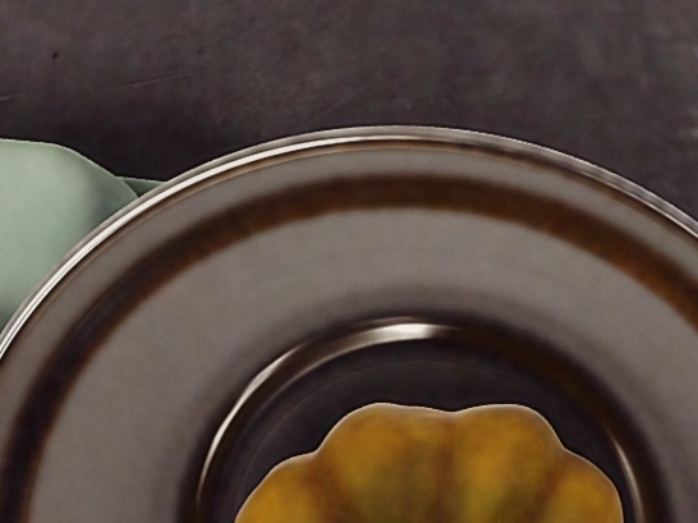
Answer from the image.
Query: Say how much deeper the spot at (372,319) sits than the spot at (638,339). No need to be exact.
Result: My estimate is 5 centimeters.
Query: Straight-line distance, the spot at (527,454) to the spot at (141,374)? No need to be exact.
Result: 8 centimeters or so.
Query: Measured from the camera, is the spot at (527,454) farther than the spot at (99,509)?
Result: no
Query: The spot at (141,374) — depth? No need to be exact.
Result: I'd say 15 centimeters.
